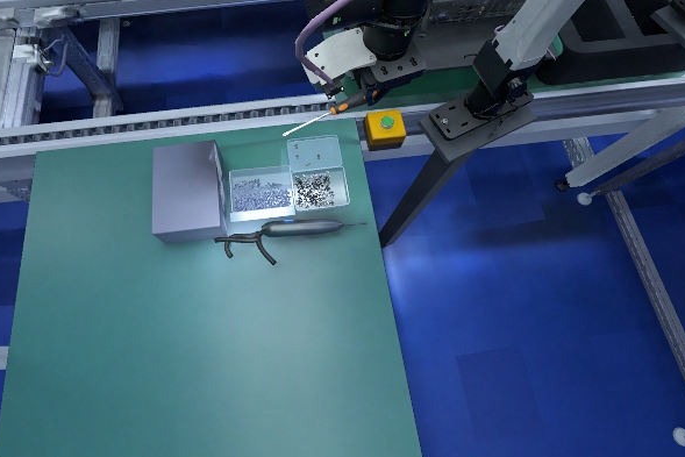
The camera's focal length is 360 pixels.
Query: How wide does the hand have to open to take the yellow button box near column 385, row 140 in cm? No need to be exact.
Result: Roughly 9cm.
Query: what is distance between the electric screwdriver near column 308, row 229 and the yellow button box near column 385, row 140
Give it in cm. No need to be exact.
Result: Around 28cm, point to point.
